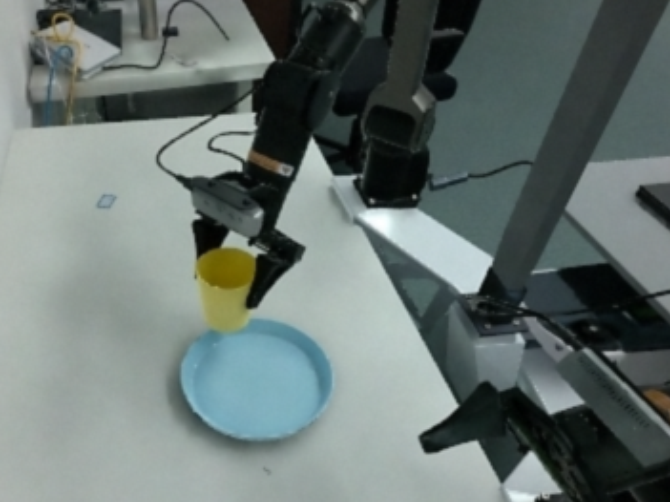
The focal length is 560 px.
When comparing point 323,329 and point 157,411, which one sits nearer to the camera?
point 157,411

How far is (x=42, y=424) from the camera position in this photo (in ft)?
1.881

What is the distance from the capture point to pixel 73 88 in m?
1.272

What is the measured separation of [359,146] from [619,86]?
1840 millimetres

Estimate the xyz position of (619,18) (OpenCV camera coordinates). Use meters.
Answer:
(0.236, -0.199, 0.588)

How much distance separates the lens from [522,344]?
0.805 meters

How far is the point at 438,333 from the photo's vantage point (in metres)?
1.025

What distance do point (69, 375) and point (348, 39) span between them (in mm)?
495

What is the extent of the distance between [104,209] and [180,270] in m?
0.211

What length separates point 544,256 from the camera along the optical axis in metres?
2.260

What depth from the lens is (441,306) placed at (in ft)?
3.284

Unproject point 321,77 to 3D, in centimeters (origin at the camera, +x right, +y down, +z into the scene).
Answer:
(-2.3, -16.6, 58.1)

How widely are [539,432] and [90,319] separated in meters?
0.549

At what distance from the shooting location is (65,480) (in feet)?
1.733

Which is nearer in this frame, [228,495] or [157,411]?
[228,495]

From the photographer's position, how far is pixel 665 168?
1.077 metres
